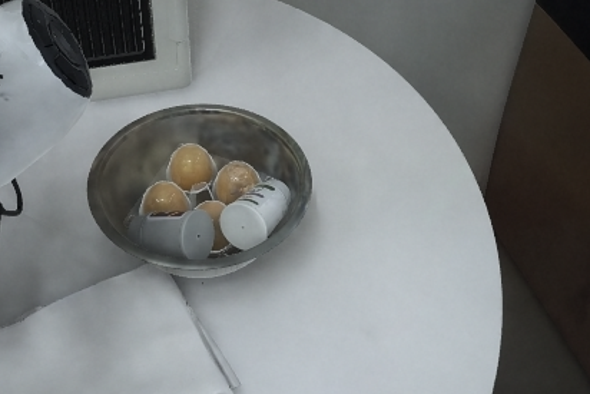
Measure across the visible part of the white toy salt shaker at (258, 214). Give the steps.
True span ≈ 3.9 cm
Opposite edges: (243, 194), (271, 232)
Apparent span = √((271 − 243)² + (232 − 194)²) = 47 px
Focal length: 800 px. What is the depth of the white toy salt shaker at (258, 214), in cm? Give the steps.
Distance from the camera = focal length × true span ÷ apparent span = 800 × 3.9 ÷ 47 = 66.4 cm
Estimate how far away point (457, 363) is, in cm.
66.6
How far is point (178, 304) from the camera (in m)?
0.687
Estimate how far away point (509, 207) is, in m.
1.640
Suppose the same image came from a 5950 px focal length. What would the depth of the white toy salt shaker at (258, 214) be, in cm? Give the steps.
Distance from the camera = focal length × true span ÷ apparent span = 5950 × 3.9 ÷ 47 = 493.7 cm
